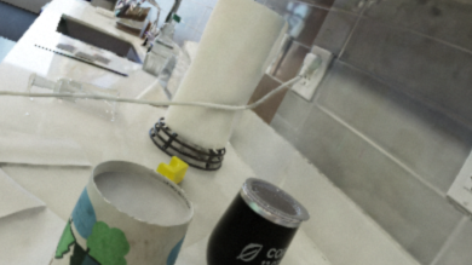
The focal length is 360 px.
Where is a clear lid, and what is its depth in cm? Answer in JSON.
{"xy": [277, 207], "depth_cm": 38.9}
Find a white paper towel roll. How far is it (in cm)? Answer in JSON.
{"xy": [223, 46], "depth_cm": 64.2}
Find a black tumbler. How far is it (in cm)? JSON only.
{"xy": [262, 238], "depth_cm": 36.6}
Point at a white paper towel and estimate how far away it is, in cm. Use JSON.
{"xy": [65, 154], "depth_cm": 49.2}
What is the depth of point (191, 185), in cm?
61.7
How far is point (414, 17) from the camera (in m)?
0.579
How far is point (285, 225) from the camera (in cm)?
36.6
